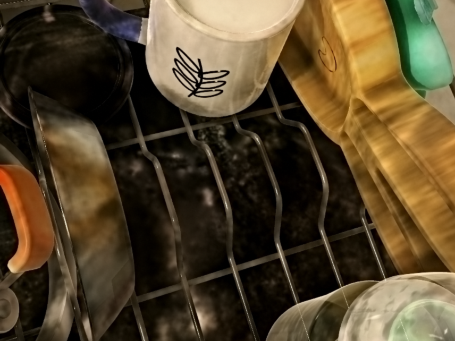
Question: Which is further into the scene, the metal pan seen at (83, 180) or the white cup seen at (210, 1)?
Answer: the white cup

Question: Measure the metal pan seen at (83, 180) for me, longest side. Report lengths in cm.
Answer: approximately 10.3 centimetres

